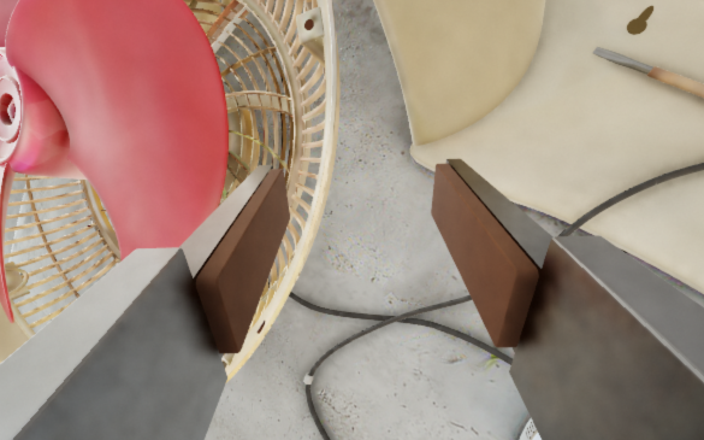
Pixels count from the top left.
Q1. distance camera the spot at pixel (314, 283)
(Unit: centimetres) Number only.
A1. 29.2

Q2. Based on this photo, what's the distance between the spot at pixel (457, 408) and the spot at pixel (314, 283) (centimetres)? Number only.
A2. 15.4

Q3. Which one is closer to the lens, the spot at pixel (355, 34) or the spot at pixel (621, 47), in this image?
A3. spot at pixel (621, 47)

